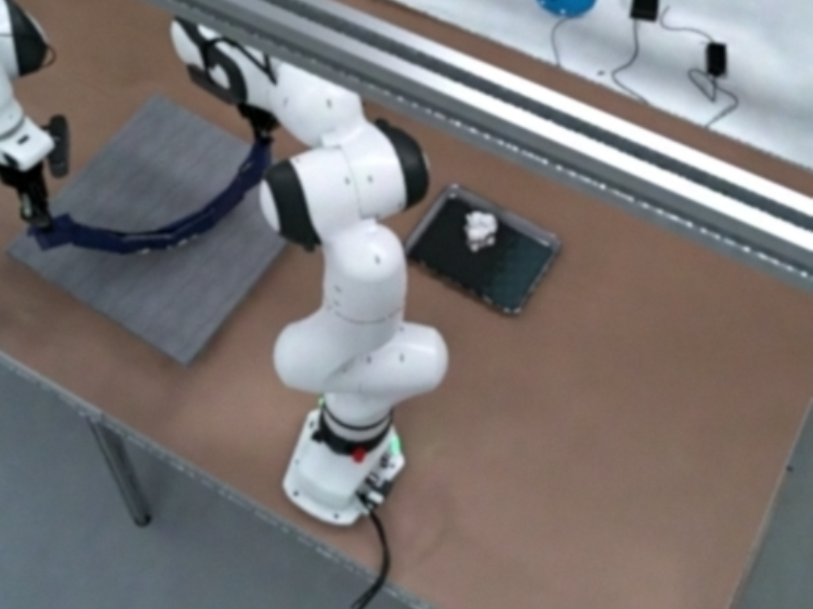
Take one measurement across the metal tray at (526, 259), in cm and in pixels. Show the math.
Physical size ≈ 26.3 cm
Edges: (423, 214), (541, 279)
Apparent size = sqrt((541 - 423)^2 + (279 - 214)^2) = 135 px
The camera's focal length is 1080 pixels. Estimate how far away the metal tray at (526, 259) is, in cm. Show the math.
Distance from the camera = focal length * physical size / apparent size = 1080 * 26.3 / 135 = 210.4 cm
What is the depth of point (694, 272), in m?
2.10
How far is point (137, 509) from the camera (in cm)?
251.8
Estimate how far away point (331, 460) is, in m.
1.79
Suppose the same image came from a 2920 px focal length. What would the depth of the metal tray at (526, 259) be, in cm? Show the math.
Distance from the camera = focal length * physical size / apparent size = 2920 * 26.3 / 135 = 568.9 cm
